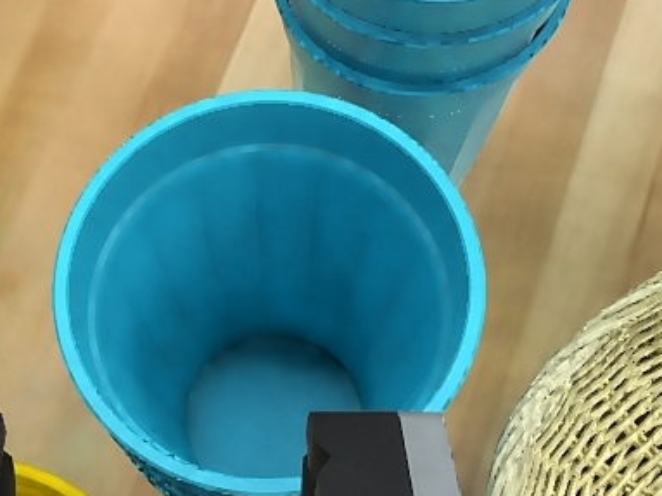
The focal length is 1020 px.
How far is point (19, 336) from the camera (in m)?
0.361
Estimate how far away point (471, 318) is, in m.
0.173
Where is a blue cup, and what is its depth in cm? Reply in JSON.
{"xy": [363, 272], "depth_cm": 23.4}
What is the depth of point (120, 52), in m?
0.391
